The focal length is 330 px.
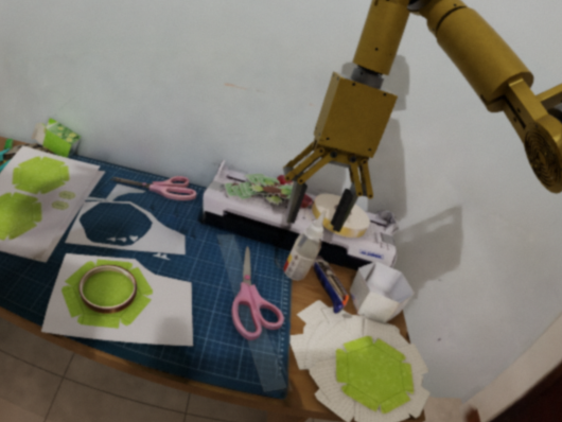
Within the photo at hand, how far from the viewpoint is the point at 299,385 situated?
401 mm

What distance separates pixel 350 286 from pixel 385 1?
18.40 inches

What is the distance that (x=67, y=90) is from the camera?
2.065ft

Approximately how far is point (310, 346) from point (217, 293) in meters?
0.16

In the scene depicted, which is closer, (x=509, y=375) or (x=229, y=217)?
(x=229, y=217)

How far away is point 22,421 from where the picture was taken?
68.3 cm

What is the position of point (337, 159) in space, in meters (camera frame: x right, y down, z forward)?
(0.079, -0.071, 0.453)

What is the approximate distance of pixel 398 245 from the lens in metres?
0.79

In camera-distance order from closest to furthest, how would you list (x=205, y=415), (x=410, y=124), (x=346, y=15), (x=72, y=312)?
1. (x=72, y=312)
2. (x=346, y=15)
3. (x=410, y=124)
4. (x=205, y=415)

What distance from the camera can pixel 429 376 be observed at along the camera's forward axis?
1.12 m

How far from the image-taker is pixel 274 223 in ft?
1.98

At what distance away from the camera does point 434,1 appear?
0.33 metres

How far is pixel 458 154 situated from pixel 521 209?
265 millimetres

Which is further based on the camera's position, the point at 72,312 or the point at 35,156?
the point at 35,156

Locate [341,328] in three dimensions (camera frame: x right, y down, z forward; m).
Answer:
(0.098, 0.185, 0.502)

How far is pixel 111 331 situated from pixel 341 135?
1.305ft

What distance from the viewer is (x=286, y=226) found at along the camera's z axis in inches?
23.82
